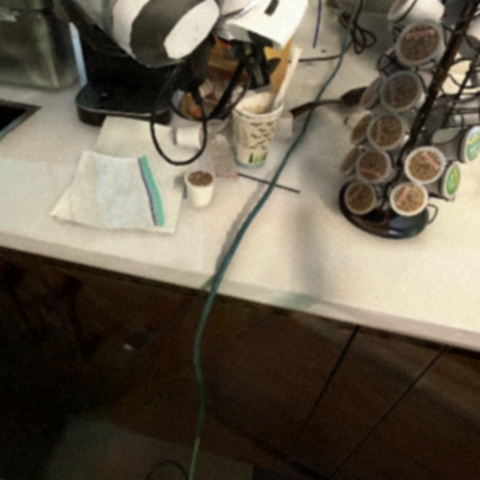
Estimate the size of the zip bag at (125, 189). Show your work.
True size ≈ 12.8 cm
Endpoints: (72, 189), (156, 189)
Size in pixels = 156 - 72 = 84 px
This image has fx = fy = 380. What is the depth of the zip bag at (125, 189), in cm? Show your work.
Depth = focal length * true size / size in pixels = 380 * 12.8 / 84 = 57.9 cm
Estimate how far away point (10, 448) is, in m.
1.089
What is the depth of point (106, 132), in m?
0.738
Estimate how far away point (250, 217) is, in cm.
57.3
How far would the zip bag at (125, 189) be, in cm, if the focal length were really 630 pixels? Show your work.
Depth = focal length * true size / size in pixels = 630 * 12.8 / 84 = 96.0 cm
